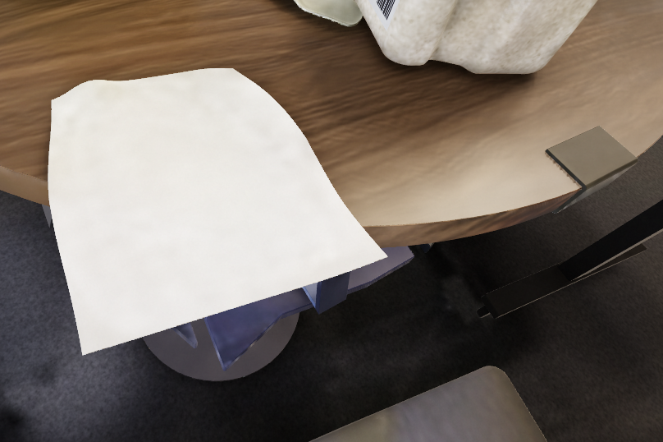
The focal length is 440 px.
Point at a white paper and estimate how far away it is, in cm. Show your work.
Position in the image: (246, 214)
Opposite edges: (54, 228), (311, 147)
Span in pixels = √((311 - 54)² + (228 - 147)²) = 269 px
True span ≈ 11.4 cm
Distance from the camera = focal length × true span / span in pixels = 440 × 11.4 / 269 = 18.6 cm
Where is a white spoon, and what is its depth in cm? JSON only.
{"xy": [313, 2], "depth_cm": 28.4}
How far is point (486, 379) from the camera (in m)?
0.878
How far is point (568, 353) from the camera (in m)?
1.351
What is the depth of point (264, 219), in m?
0.181
